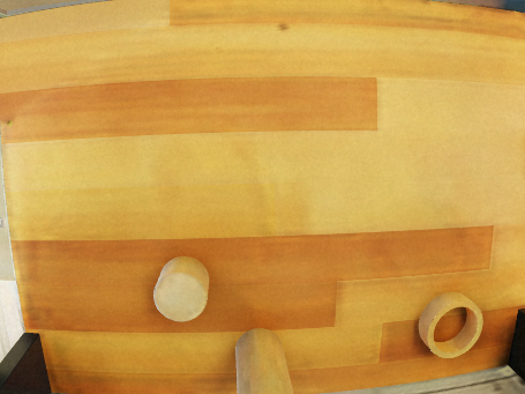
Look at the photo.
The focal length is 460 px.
Query: Any idea how wide the short wooden cylinder at pixel (192, 277) is? Use mm.
Result: 28 mm.
Query: Report the depth value at the wooden ring. Use mm.
Result: 262 mm.
Query: Judging from the image, how far is the wooden ring at pixel (449, 351) from the short wooden cylinder at pixel (192, 277)? Use mm.
Result: 172 mm.
